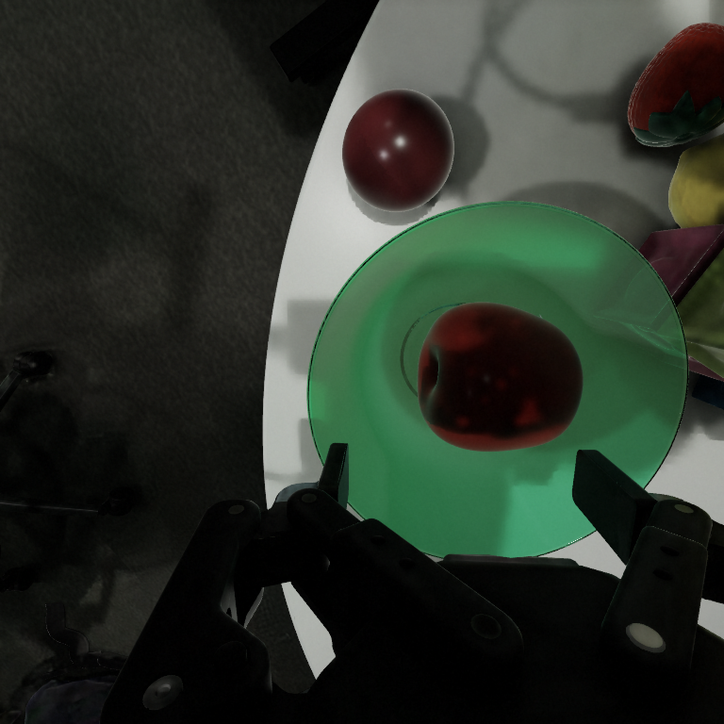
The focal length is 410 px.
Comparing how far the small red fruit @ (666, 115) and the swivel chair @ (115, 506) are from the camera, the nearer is the small red fruit.
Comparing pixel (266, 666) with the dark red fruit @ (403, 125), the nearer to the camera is pixel (266, 666).
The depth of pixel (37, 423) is 1.070 metres.
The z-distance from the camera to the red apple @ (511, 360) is 0.171 metres.
